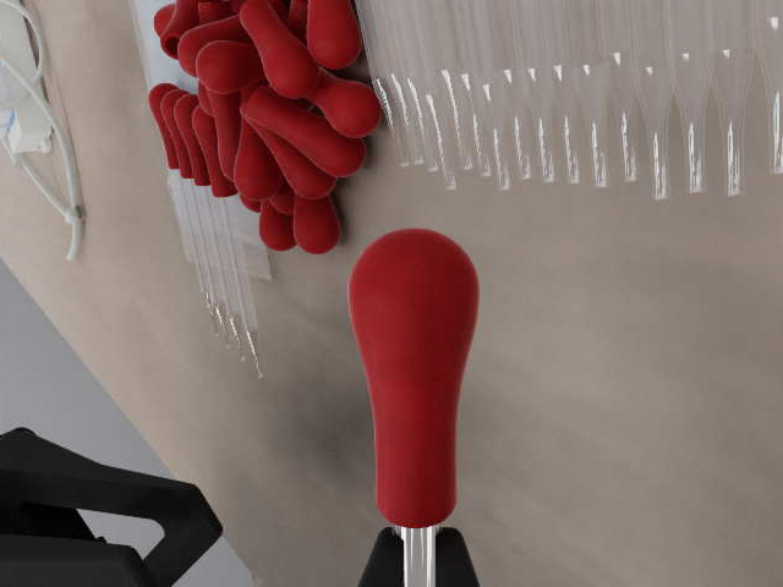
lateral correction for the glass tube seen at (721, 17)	right
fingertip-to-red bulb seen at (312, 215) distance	16 cm
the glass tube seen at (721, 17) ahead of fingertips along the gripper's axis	6 cm
